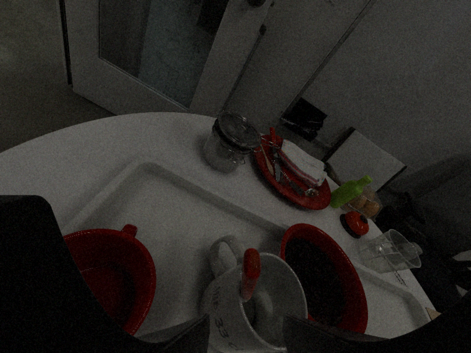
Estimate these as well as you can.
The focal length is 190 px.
The forward distance from the fingertips along the gripper's pointing direction to the spot at pixel (171,171) is 22 centimeters.
Measured left/right from the fingertips, the clear plastic cup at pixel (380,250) sits 29 centimeters right.
Along the tool axis, the red handled utensil at pixel (248,276) sits beyond the tool tip by 1 centimeter.
